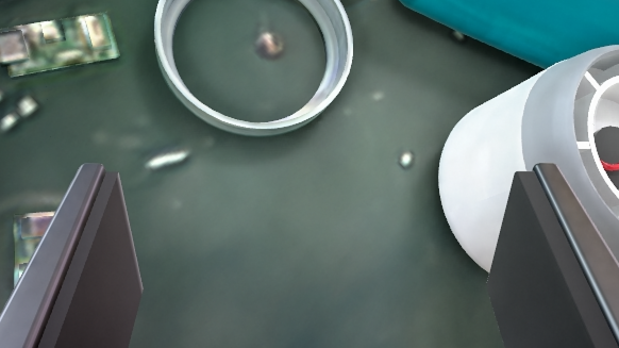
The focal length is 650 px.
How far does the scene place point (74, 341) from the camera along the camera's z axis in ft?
0.282

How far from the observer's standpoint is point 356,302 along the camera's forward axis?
7.44 inches

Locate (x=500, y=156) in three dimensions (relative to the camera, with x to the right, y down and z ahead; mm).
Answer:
(49, -4, 168)

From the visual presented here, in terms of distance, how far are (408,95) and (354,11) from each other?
3.4cm

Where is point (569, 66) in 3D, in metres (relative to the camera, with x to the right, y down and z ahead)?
(0.064, -0.026, 0.161)

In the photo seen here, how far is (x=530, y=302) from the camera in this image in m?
0.101

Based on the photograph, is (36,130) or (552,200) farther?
(36,130)

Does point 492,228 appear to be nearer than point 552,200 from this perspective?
No

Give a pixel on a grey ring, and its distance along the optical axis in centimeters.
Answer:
(335, 16), 20.4 centimeters

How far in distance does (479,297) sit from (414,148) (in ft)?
0.164

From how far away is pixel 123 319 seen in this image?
0.110m

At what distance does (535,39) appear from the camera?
0.667 feet

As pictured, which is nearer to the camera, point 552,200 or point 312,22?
point 552,200

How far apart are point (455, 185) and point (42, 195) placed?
11.4 cm

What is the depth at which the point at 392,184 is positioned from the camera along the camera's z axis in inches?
7.97

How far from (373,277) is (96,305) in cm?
11.0

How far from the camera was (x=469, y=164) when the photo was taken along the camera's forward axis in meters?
0.180

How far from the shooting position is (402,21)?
0.220 metres
